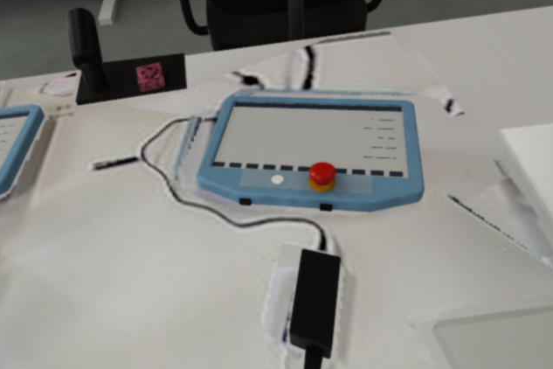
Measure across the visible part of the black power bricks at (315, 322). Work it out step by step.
Real size ≈ 4.6 cm
Opposite edges: (290, 320), (334, 324)
Size in pixels = √((334 − 290)² + (324 − 320)²) = 44 px
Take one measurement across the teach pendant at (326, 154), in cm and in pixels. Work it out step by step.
Real size ≈ 29.8 cm
Opposite edges: (205, 151), (420, 157)
Size in pixels = √((420 − 205)² + (157 − 151)²) = 215 px
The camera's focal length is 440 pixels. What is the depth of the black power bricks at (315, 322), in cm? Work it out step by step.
Distance from the camera = focal length × real size / size in pixels = 440 × 4.6 / 44 = 46.0 cm
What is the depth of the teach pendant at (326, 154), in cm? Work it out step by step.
Distance from the camera = focal length × real size / size in pixels = 440 × 29.8 / 215 = 61.0 cm
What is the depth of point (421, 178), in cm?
55.6
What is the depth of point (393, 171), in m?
0.57
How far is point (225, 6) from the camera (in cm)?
111.5
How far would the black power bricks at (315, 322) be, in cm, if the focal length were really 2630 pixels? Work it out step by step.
Distance from the camera = focal length × real size / size in pixels = 2630 × 4.6 / 44 = 275.0 cm
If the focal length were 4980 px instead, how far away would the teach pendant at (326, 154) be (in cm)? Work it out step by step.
Distance from the camera = focal length × real size / size in pixels = 4980 × 29.8 / 215 = 690.3 cm
